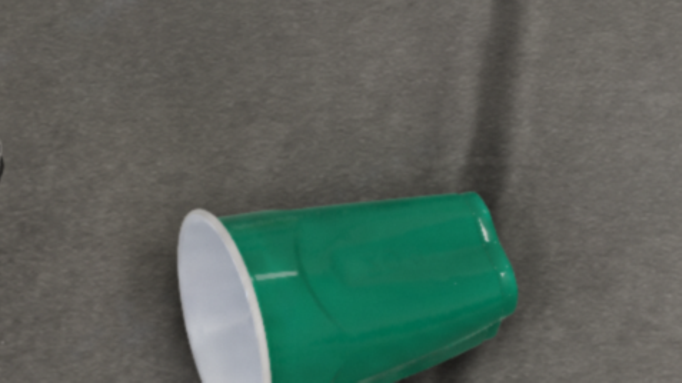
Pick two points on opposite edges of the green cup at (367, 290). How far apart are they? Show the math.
True size ≈ 14.3 cm
Edge pixels: (181, 303), (516, 281)
Apparent size = √((516 − 181)² + (303 − 281)²) = 336 px
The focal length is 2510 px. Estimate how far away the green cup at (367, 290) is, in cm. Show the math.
Distance from the camera = focal length × true size / apparent size = 2510 × 14.3 / 336 = 106.8 cm
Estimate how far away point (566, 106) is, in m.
1.124
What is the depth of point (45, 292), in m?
1.087
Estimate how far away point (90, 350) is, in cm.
107.6
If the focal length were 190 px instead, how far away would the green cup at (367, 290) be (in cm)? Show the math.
Distance from the camera = focal length × true size / apparent size = 190 × 14.3 / 336 = 8.1 cm
